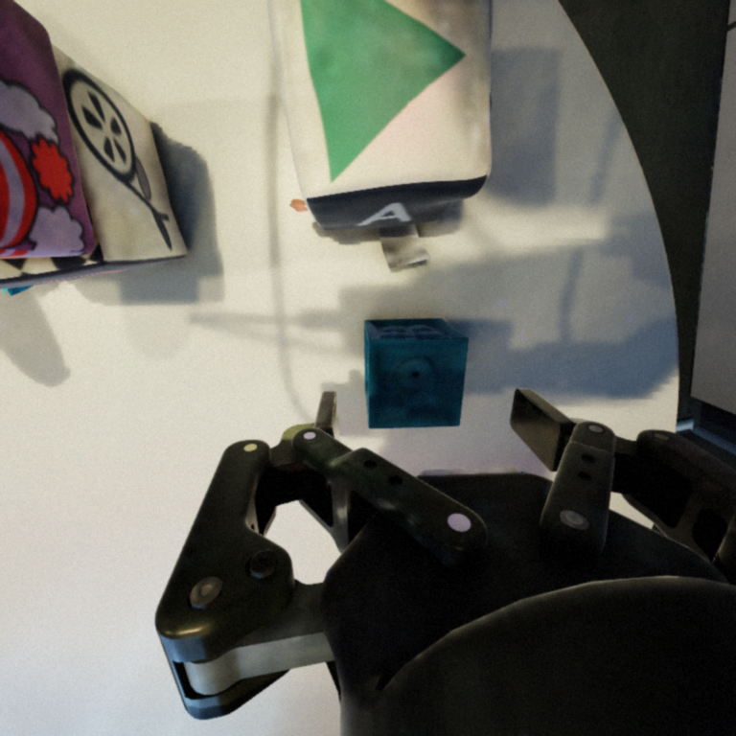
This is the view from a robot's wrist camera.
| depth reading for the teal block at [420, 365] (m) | 0.179 |
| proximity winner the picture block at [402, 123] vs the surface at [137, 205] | picture block at [402, 123] |
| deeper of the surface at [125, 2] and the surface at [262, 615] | surface at [125, 2] |
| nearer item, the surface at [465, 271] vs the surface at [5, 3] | surface at [5, 3] |
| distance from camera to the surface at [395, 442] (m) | 0.256 |
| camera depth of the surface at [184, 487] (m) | 0.261 |
